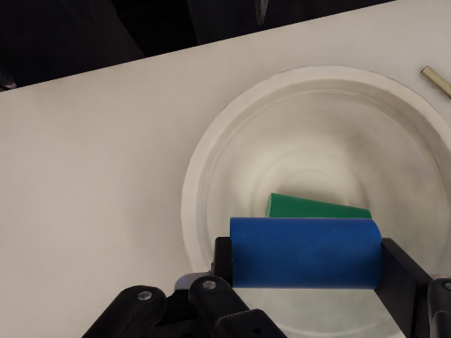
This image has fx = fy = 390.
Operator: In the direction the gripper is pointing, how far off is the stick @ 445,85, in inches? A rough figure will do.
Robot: 4 in
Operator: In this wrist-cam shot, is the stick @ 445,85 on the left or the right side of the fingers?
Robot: right
